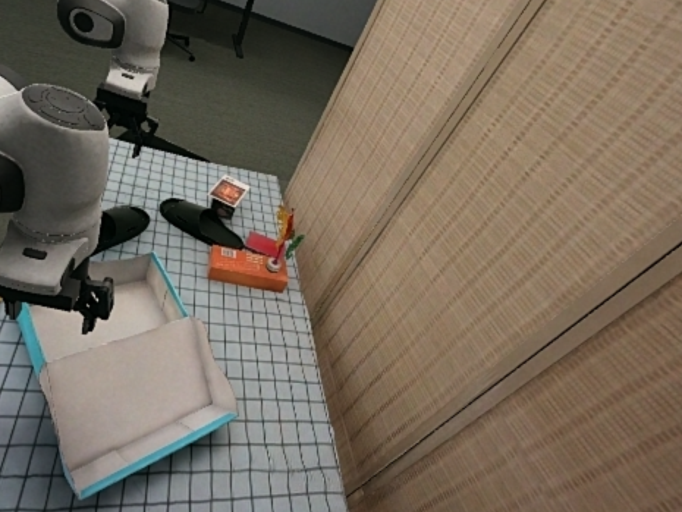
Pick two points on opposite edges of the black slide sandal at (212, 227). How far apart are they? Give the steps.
Physical size: about 26.7 cm
Endpoints: (161, 202), (243, 243)
Size in the image = sqrt((243 - 161)^2 + (243 - 202)^2) = 92 px
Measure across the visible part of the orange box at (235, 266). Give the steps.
Physical size: about 21.8 cm
Endpoints: (208, 261), (287, 277)
Size in the image = sqrt((287 - 208)^2 + (277 - 261)^2) = 81 px
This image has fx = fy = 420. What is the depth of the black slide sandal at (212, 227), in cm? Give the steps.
Distance = focal length * physical size / size in the image = 420 * 26.7 / 92 = 121.9 cm
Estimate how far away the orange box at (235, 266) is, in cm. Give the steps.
Distance = focal length * physical size / size in the image = 420 * 21.8 / 81 = 113.0 cm
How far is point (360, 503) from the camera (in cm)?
111.4
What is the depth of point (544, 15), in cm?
75.2
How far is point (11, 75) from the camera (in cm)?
45.5
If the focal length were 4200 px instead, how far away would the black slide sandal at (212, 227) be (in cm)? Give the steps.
Distance = focal length * physical size / size in the image = 4200 * 26.7 / 92 = 1218.9 cm
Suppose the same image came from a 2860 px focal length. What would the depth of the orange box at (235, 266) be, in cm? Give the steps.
Distance = focal length * physical size / size in the image = 2860 * 21.8 / 81 = 769.7 cm
